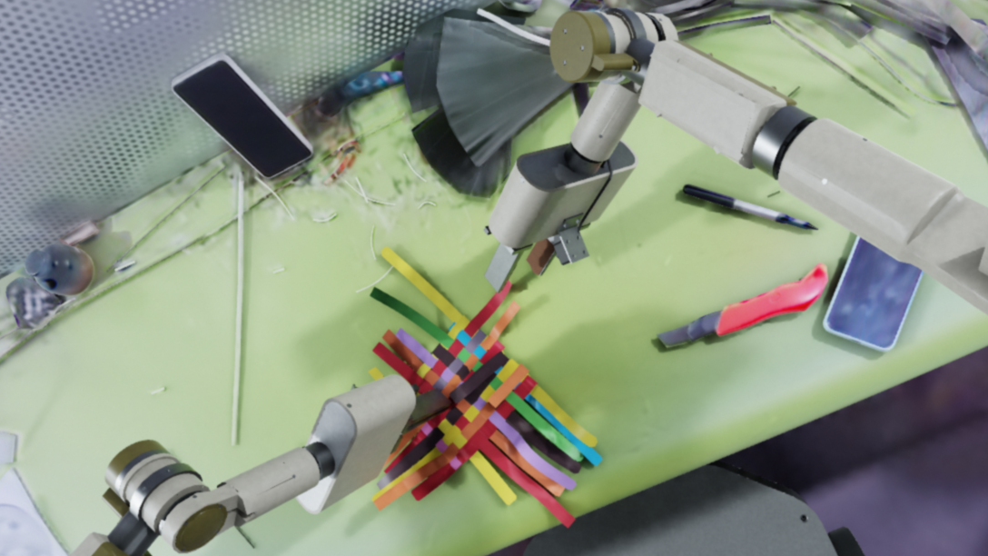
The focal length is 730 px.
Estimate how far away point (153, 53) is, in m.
0.795
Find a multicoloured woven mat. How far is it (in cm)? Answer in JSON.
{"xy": [488, 402], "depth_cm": 85.7}
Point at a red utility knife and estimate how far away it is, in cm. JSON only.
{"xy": [728, 316], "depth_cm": 79.5}
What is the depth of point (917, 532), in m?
1.432
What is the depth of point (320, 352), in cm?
91.8
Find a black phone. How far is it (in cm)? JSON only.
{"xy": [197, 88], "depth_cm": 84.6}
